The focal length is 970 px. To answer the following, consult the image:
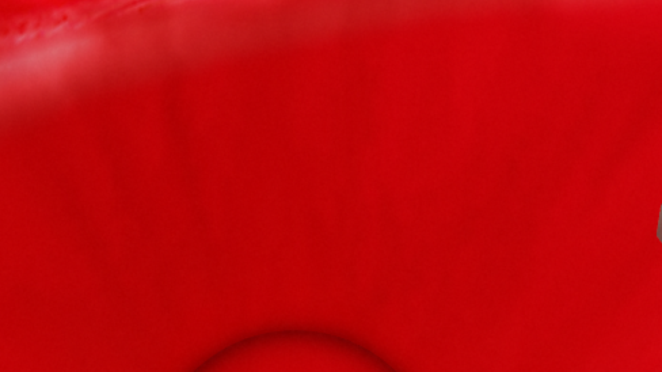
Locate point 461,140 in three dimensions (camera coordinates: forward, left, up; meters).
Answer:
(0.123, -0.016, 0.006)

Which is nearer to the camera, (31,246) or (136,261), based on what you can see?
(31,246)

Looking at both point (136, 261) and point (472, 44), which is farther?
point (136, 261)

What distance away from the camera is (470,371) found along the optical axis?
143 millimetres

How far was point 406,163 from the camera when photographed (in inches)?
5.18

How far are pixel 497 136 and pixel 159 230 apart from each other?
0.162 ft

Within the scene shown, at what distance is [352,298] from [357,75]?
1.93 inches

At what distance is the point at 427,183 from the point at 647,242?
0.042 m

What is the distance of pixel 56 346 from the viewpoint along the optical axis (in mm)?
122

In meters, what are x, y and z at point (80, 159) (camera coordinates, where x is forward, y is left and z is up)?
(0.117, 0.030, 0.003)

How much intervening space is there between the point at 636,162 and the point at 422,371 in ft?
0.237

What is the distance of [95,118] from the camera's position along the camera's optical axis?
4.54 inches

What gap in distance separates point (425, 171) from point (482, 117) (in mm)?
15

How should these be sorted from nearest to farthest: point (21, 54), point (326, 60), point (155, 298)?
point (21, 54) < point (326, 60) < point (155, 298)

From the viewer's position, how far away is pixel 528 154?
0.115 m

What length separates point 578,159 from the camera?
0.351 feet

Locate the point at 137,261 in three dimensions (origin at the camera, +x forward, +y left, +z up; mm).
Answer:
(137, 27, -11)

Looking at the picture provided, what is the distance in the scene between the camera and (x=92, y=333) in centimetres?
13.2

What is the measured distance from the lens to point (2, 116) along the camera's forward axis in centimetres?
10.2

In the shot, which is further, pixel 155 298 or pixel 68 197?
pixel 155 298

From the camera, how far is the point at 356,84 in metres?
0.124

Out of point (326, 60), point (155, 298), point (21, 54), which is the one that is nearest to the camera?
point (21, 54)

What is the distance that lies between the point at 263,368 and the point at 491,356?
4.7cm
